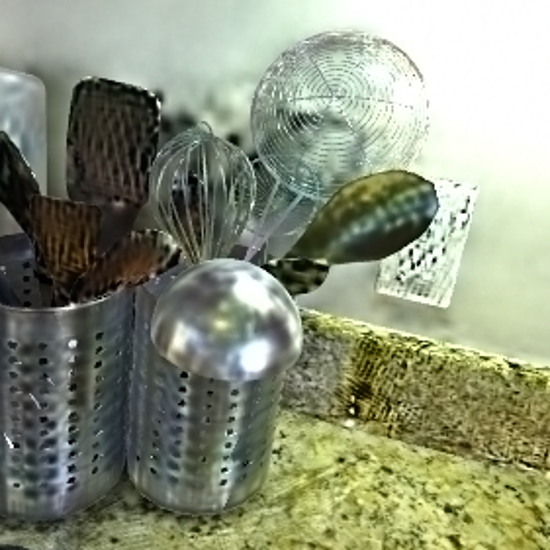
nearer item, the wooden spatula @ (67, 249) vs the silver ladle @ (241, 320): the silver ladle
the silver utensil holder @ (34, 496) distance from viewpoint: 0.498 m
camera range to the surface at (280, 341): 0.367 m
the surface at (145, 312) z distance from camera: 0.480 m
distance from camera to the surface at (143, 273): 0.426 m
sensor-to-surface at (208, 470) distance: 0.513 m
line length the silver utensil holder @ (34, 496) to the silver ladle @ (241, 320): 0.248 m
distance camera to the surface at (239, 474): 0.527 m
